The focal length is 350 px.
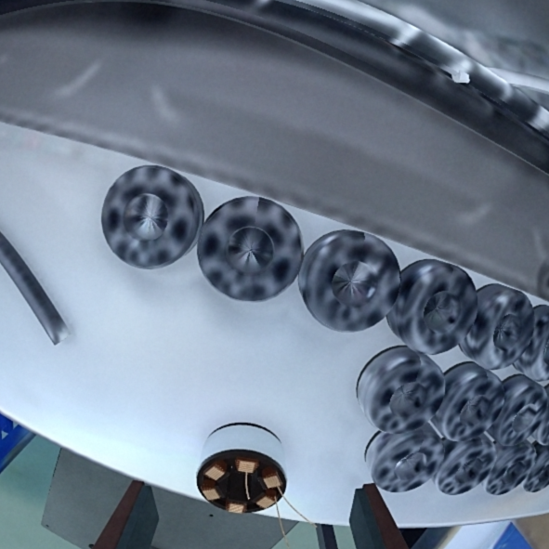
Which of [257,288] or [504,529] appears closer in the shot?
[257,288]

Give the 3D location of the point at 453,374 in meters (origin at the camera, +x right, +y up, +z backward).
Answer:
(0.077, -0.044, -0.132)

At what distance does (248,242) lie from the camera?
11.6 cm

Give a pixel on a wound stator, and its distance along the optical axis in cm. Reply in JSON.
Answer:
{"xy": [261, 475], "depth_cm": 11.8}

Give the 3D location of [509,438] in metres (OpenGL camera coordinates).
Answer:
(0.114, -0.082, -0.131)

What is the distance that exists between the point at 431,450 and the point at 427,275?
0.258ft

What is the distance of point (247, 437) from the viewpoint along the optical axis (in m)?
0.126

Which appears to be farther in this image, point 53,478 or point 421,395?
point 53,478

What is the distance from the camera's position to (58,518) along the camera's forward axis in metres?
0.667

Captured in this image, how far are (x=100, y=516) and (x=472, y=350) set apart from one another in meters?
0.948

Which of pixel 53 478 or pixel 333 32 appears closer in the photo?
pixel 333 32

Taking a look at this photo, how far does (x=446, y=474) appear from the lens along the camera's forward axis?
0.132 meters

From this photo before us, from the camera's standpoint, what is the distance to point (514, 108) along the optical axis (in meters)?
0.090

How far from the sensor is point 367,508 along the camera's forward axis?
0.095 meters

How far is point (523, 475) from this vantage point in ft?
0.450

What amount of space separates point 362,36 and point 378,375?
0.118 m

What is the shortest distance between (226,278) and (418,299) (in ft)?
0.219

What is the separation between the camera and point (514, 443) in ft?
0.432
